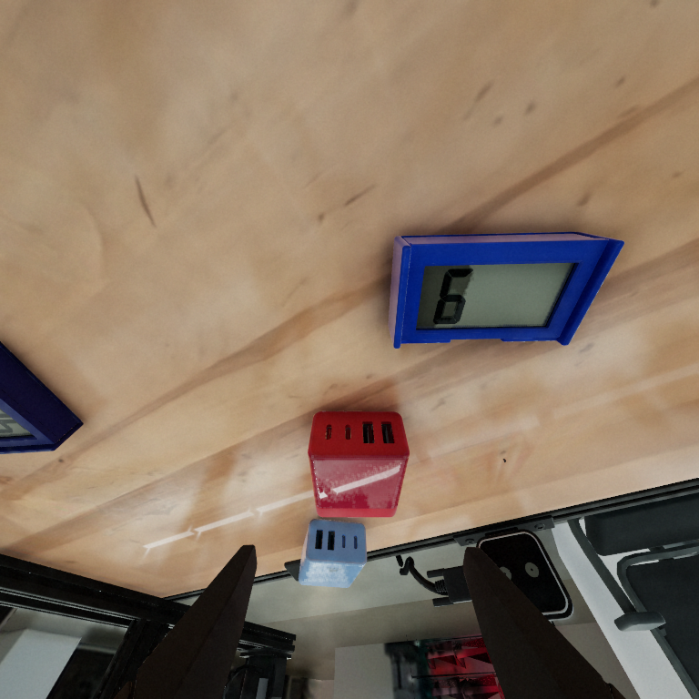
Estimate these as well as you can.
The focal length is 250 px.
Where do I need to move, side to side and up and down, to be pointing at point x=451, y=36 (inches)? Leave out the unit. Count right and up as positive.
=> [+0.8, +5.8]
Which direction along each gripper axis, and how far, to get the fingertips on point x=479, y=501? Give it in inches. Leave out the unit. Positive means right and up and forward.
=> [+3.6, -2.5, +3.4]
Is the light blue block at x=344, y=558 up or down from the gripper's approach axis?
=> down
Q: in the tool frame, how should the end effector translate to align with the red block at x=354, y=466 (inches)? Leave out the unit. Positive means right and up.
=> [-0.1, +0.5]
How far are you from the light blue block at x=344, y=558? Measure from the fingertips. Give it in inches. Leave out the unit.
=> 4.8
